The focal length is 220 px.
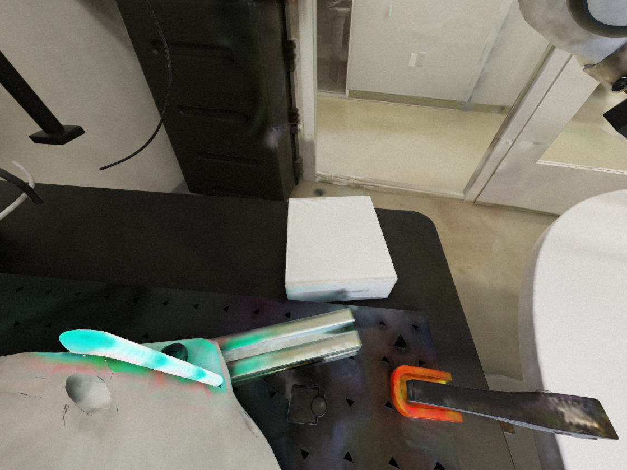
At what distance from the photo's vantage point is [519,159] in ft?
3.609

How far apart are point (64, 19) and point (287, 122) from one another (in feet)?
2.650

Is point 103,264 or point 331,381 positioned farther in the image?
point 103,264

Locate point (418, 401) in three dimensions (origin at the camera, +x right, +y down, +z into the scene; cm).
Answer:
(6.3, 9.6, 13.1)

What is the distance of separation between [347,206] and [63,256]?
0.962ft

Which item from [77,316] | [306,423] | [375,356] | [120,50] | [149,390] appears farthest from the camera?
[120,50]

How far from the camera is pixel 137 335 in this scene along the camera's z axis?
0.184 metres

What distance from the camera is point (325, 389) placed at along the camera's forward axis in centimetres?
15.4

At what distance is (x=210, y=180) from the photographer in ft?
4.184

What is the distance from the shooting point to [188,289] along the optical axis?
0.220 metres

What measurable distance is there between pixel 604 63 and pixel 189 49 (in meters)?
1.085

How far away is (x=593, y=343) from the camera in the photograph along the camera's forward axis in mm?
190

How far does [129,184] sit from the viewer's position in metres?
1.144

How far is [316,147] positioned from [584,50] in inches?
50.64

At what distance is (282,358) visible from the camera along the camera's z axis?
144mm

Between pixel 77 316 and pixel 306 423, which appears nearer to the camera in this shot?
pixel 306 423

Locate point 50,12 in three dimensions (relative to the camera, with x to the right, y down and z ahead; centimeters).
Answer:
(-85.1, -73.9, 77.2)

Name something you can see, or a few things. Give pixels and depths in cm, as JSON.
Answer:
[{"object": "white box", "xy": [360, 293], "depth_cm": 19.3}]
